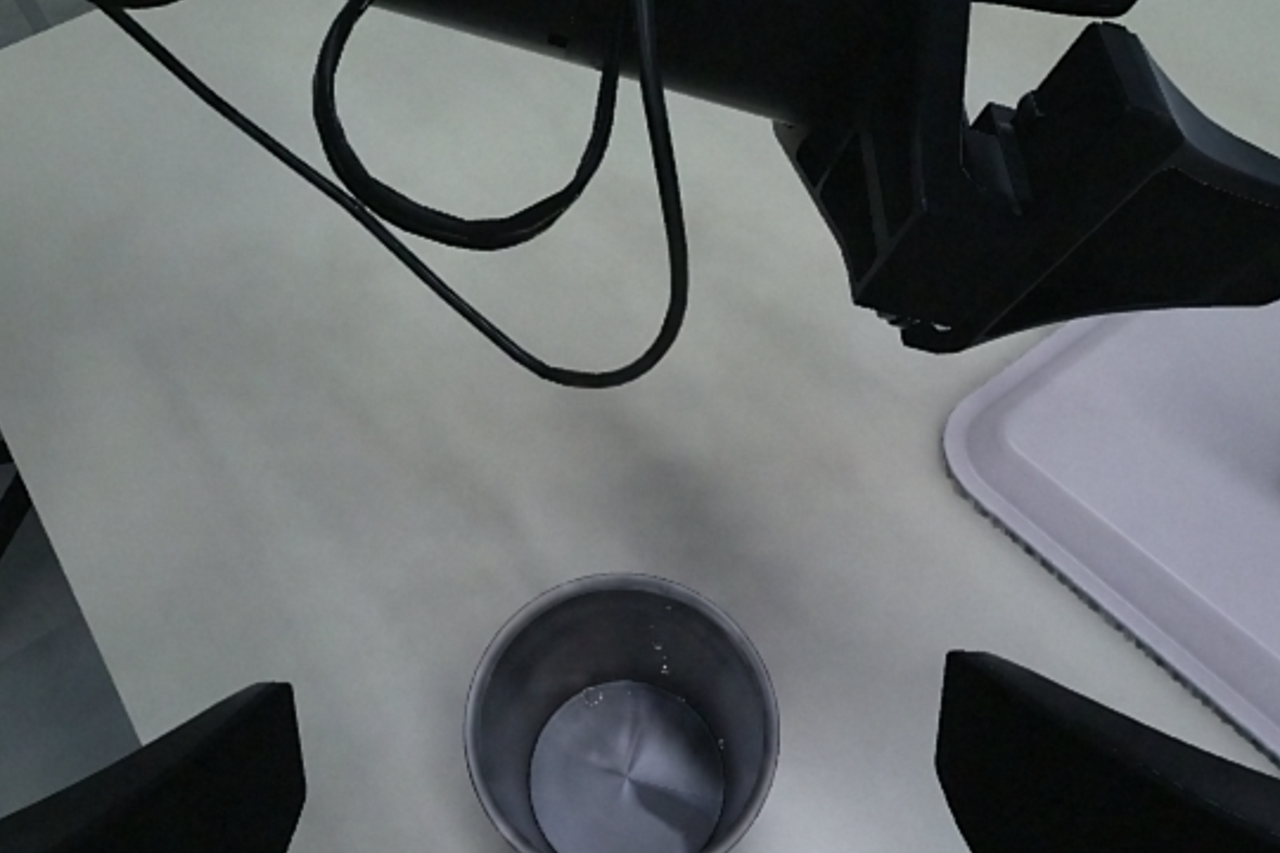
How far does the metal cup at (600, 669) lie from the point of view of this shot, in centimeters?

About 24.0 centimeters from the camera.

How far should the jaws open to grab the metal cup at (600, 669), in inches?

Probably around 2.7 inches.

